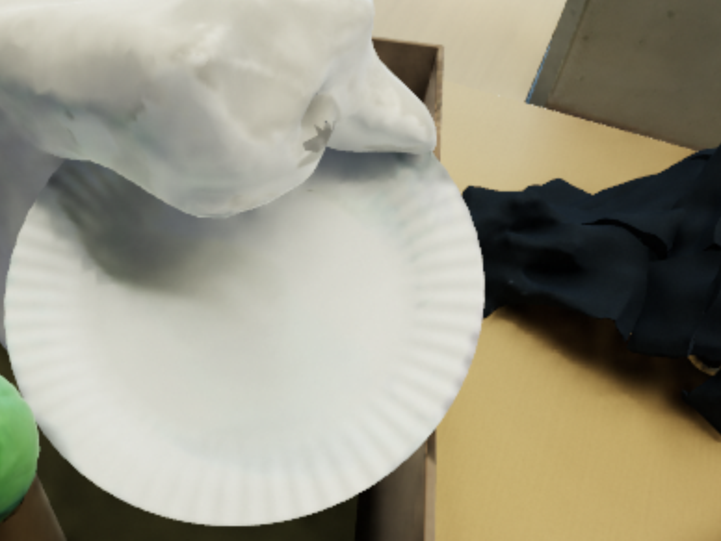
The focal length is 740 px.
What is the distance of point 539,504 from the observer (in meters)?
0.619

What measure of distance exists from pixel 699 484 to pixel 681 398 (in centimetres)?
9.1

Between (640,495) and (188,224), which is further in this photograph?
(640,495)

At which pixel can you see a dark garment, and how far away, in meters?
(662, 244), 0.695 meters

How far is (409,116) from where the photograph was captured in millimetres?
356

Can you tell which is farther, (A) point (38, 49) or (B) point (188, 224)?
(B) point (188, 224)

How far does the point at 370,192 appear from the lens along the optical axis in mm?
382

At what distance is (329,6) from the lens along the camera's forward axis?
1.019ft

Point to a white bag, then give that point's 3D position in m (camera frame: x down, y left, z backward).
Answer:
[244, 41], at (-0.086, 0.045, -0.286)

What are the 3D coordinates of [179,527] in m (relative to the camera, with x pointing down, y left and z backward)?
(0.157, 0.110, -0.433)

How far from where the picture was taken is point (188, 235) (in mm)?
372

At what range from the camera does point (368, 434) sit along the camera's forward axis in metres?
0.327

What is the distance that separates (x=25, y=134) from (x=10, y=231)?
0.292ft

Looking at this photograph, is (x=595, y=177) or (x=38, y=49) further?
(x=595, y=177)

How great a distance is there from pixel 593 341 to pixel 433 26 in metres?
0.625

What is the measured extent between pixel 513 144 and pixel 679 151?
215 mm

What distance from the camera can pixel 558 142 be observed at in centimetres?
100.7

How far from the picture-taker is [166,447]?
0.327 meters

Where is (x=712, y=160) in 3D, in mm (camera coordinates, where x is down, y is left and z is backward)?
(-92, -301, -699)
